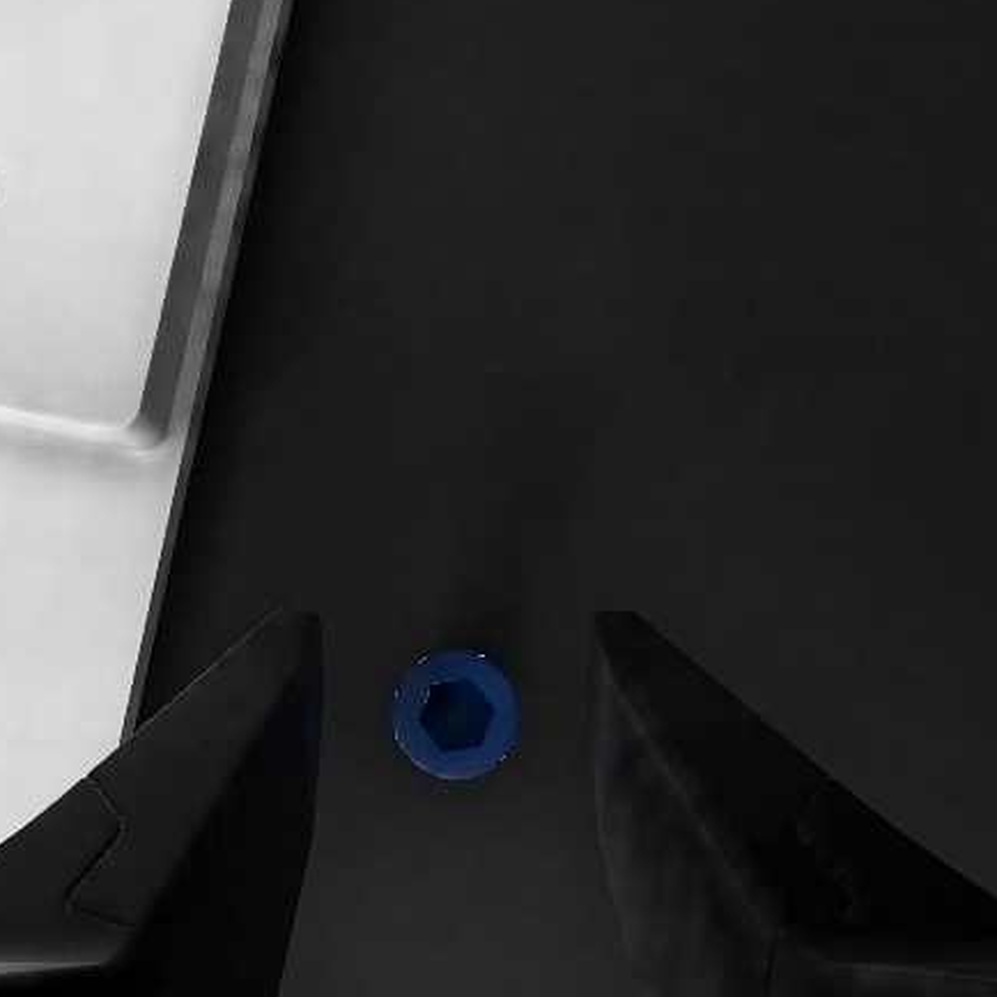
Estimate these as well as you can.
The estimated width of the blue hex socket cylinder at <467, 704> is 0.013 meters.
